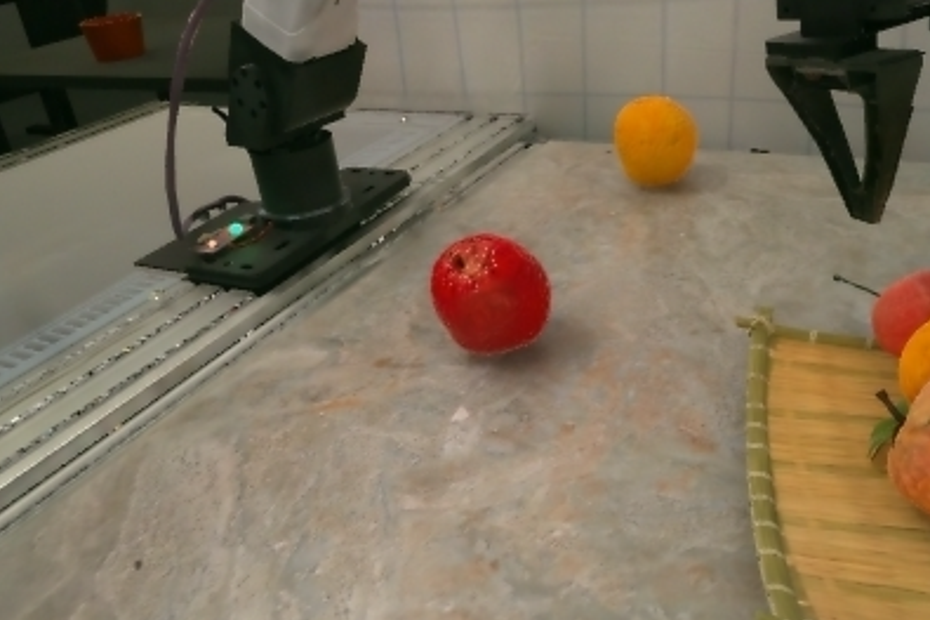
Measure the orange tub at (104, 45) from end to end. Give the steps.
Actual size ≈ 8.9 cm
Edge pixels: (87, 42), (143, 33)
Size in pixels = √((143 − 87)² + (42 − 33)²) = 57 px
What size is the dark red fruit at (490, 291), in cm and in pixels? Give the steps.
Actual size ≈ 6.5 cm
Edge pixels: (464, 238), (517, 346)
Size in pixels = √((517 − 464)² + (346 − 238)²) = 120 px
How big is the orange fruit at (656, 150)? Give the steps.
Actual size ≈ 6.8 cm
Edge pixels: (656, 97), (656, 186)
Size in pixels = 186 − 97 = 89 px
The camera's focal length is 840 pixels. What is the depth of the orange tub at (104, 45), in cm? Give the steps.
Depth = focal length × actual size / size in pixels = 840 × 8.9 / 57 = 131.2 cm
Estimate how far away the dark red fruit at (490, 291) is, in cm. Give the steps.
Depth = focal length × actual size / size in pixels = 840 × 6.5 / 120 = 45.5 cm
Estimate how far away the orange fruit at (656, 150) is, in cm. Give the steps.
Depth = focal length × actual size / size in pixels = 840 × 6.8 / 89 = 64.2 cm
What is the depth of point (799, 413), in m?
0.377
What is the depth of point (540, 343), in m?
0.477
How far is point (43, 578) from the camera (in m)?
0.352
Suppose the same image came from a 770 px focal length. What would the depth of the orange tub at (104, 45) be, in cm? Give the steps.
Depth = focal length × actual size / size in pixels = 770 × 8.9 / 57 = 120.2 cm
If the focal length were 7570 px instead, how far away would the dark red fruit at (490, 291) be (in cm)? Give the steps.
Depth = focal length × actual size / size in pixels = 7570 × 6.5 / 120 = 410.0 cm
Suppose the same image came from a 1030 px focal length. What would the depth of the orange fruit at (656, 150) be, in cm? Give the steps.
Depth = focal length × actual size / size in pixels = 1030 × 6.8 / 89 = 78.7 cm
